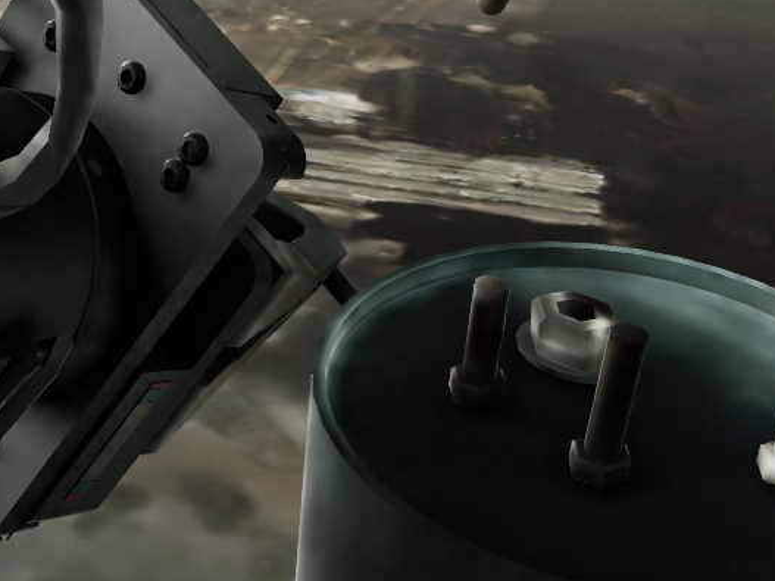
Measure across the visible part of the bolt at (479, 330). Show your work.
True size ≈ 2.1 cm
Endpoints: (476, 408), (482, 276)
Apparent size = √((482 - 476)² + (408 - 276)²) = 132 px
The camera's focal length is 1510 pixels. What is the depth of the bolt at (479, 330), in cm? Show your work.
Distance = focal length · true size / apparent size = 1510 · 2.1 / 132 = 24.0 cm
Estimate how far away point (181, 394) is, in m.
0.29
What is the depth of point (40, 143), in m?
0.21
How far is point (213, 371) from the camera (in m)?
0.30
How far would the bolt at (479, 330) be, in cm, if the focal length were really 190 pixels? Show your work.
Distance = focal length · true size / apparent size = 190 · 2.1 / 132 = 3.0 cm
